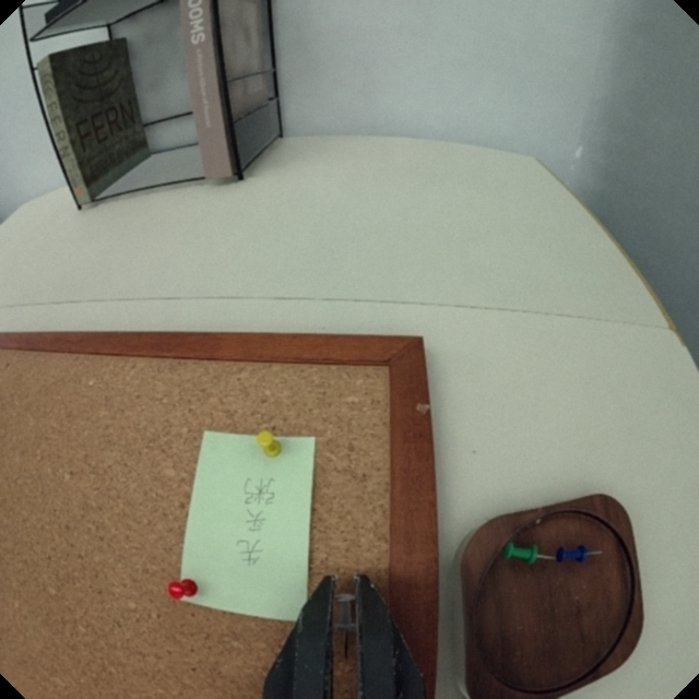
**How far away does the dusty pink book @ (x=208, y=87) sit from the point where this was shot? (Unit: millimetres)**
248 millimeters.

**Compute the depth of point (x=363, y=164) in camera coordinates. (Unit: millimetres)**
363 millimeters.

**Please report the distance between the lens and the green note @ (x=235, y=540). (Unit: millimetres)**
107 millimeters.

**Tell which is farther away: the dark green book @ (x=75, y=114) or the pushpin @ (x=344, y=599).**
The dark green book.

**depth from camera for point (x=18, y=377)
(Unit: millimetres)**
155 millimeters.

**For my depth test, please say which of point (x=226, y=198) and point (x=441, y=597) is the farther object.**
Point (x=226, y=198).

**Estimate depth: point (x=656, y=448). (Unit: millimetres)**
132 millimeters.

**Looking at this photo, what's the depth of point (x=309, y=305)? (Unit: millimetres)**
207 millimeters.

